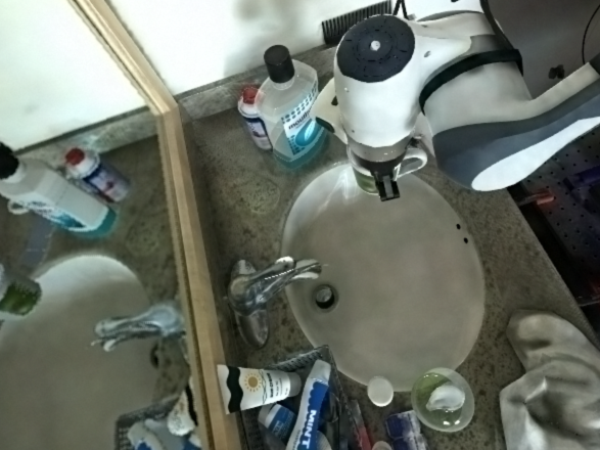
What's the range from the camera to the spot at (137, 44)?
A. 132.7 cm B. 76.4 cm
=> B. 76.4 cm
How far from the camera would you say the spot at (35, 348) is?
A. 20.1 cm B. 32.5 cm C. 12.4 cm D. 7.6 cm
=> B. 32.5 cm
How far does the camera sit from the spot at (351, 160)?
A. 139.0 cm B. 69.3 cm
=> B. 69.3 cm
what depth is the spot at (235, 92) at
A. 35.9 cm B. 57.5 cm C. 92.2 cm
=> C. 92.2 cm
